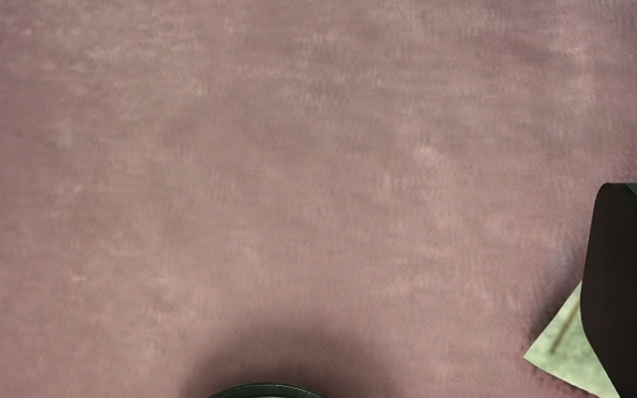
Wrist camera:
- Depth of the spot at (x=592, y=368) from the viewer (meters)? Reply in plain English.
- Close to 0.251 m.
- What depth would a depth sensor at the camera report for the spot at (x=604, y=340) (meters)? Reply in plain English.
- Estimated at 0.094 m.
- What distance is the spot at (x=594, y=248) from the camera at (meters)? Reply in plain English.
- Estimated at 0.098 m.
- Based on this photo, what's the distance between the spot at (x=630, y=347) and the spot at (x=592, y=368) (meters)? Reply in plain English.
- That's roughly 0.178 m.
